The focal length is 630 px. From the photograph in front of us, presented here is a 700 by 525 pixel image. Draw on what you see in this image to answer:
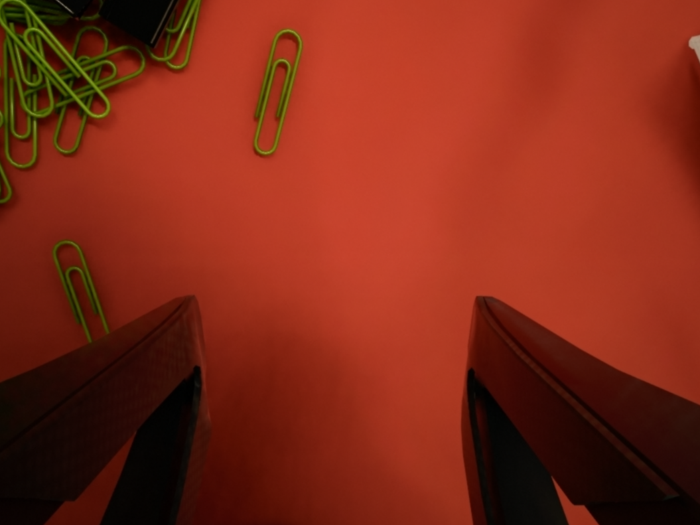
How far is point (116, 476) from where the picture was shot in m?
0.185

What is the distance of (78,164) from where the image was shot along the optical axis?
158mm

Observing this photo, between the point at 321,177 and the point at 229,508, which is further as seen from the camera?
the point at 229,508

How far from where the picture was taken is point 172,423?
9.3cm

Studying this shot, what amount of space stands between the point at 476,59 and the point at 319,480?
0.132 meters

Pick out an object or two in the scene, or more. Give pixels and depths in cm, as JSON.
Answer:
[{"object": "green paper clip", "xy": [96, 58], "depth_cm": 14.8}]

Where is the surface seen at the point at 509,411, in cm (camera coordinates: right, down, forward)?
(1.9, 1.8, 7.6)

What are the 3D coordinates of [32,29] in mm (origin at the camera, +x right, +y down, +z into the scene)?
(-71, -52, 140)

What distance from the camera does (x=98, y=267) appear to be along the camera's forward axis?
167 mm

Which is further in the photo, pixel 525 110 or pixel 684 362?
pixel 684 362

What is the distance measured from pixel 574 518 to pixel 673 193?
0.370 ft

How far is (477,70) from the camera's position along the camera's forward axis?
167 millimetres

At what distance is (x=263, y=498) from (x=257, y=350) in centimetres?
5.0

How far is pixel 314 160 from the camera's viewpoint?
0.167m

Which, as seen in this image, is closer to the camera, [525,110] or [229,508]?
[525,110]

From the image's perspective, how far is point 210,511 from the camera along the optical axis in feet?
0.633

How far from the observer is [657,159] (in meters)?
0.183

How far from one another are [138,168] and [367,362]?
0.084 m
